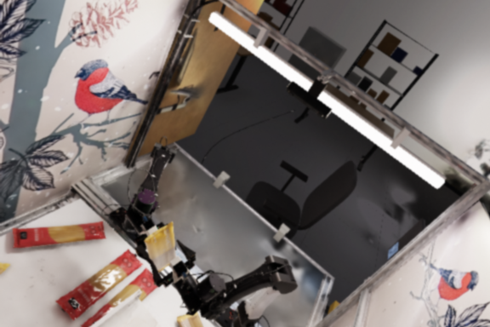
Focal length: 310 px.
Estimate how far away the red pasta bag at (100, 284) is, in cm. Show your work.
Real size ≈ 8.2 cm
Opposite edges: (93, 274), (107, 293)
Size in the image = sqrt((107 - 93)^2 + (293 - 274)^2) = 24 px
Distance = focal length * real size / size in the image = 310 * 8.2 / 24 = 105.9 cm
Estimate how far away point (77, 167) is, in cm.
133.0
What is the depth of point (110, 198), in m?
1.42
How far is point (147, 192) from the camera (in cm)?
109.0
